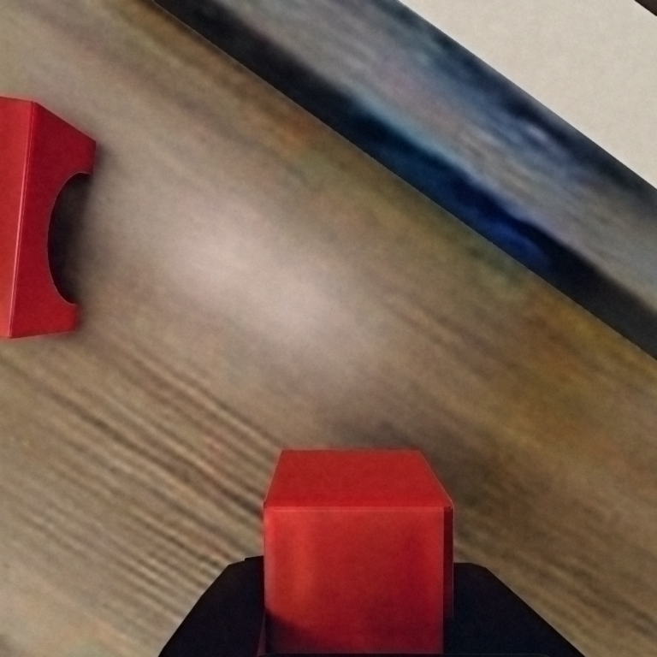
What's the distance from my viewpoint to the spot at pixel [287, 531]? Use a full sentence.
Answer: The distance between the lens and the spot at pixel [287, 531] is 7.4 cm.
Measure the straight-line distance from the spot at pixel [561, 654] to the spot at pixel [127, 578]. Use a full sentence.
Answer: A string stretched from the spot at pixel [561, 654] to the spot at pixel [127, 578] would measure 13.8 cm.
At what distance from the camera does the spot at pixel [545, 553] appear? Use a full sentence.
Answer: The camera is separated from the spot at pixel [545, 553] by 15.3 cm.
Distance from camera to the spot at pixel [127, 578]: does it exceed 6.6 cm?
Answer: Yes
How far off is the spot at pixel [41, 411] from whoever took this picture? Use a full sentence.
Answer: The z-distance from the camera to the spot at pixel [41, 411] is 15.0 cm.
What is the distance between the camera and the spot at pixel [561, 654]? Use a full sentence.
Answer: The spot at pixel [561, 654] is at a depth of 6.6 cm.
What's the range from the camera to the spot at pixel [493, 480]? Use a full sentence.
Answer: The spot at pixel [493, 480] lies at roughly 15.1 cm from the camera.
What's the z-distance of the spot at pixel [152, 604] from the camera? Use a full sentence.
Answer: Measured from the camera, the spot at pixel [152, 604] is 15.4 cm away.
